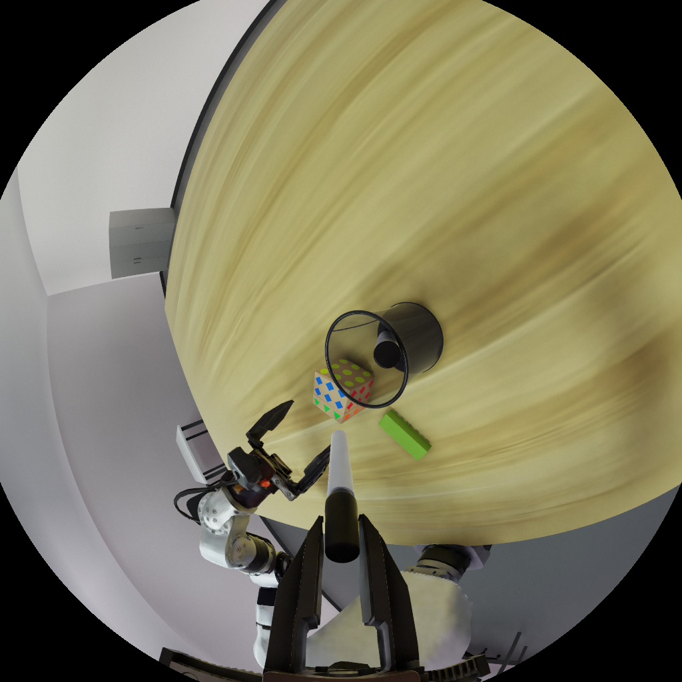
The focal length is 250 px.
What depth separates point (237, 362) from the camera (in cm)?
60.5

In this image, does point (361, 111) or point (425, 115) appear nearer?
point (425, 115)

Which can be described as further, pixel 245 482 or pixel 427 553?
pixel 427 553

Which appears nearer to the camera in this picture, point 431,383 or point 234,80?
point 431,383

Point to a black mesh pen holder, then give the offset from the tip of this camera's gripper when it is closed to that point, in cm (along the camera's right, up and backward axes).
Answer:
(381,389), offset (4.0, 3.4, -15.0)

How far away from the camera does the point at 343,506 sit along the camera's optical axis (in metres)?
0.096

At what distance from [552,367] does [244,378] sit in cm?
61.2

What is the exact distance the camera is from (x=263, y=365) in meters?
0.515

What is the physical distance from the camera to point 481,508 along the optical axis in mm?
251

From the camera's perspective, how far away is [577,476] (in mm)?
163

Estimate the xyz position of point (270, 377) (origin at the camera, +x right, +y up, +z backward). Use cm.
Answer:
(-14.5, -7.6, -50.6)

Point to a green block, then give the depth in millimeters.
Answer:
(412,438), 290 millimeters

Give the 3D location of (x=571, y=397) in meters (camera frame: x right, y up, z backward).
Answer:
(0.221, -0.055, -0.169)

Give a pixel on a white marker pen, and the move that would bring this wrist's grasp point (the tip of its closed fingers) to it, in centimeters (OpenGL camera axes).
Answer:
[338,484], offset (-0.2, 0.8, -2.0)

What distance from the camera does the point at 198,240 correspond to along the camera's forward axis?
0.653m

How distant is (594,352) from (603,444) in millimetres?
102

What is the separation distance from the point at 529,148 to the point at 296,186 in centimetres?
32.2

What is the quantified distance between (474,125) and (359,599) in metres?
0.640

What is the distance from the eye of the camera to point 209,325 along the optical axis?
0.695m

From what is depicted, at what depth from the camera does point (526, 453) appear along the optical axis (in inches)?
8.15
